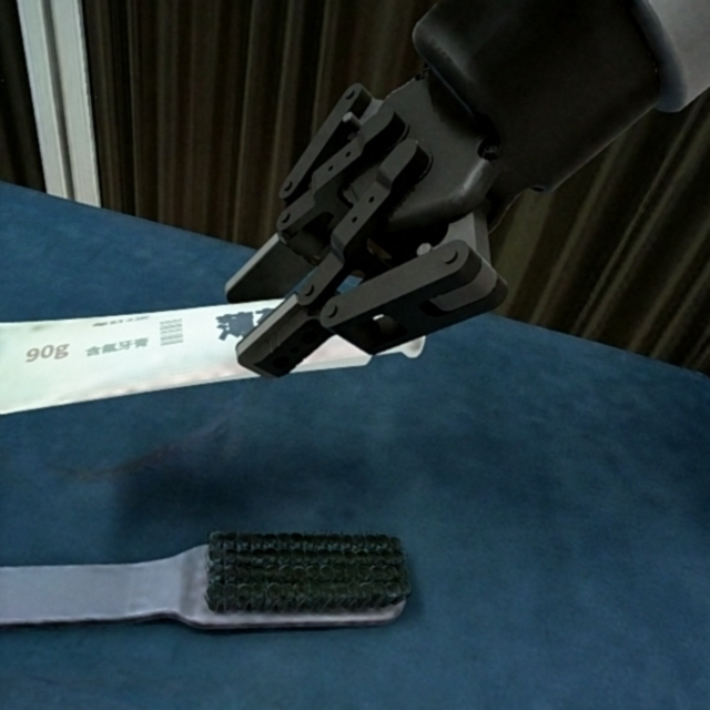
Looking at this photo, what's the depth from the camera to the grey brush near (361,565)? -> 27.7 cm
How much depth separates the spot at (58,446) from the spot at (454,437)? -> 6.1 cm
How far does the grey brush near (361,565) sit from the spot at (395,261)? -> 14.2 cm
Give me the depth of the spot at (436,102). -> 21.6 cm
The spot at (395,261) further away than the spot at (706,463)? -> no
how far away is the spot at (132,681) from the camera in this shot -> 24.2 cm
